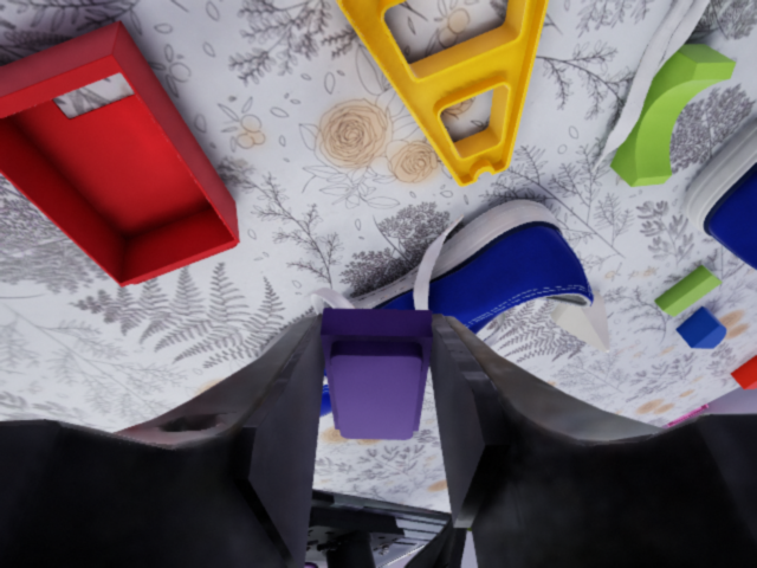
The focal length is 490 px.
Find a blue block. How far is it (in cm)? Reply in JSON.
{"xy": [710, 326], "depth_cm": 48.1}
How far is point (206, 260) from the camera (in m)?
0.287
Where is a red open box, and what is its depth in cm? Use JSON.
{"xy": [114, 193], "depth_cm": 23.9}
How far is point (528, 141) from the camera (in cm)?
28.5
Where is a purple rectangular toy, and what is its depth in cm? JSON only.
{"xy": [390, 404], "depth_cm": 15.8}
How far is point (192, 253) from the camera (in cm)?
24.0
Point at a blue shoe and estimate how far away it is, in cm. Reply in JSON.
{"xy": [503, 270], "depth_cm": 29.1}
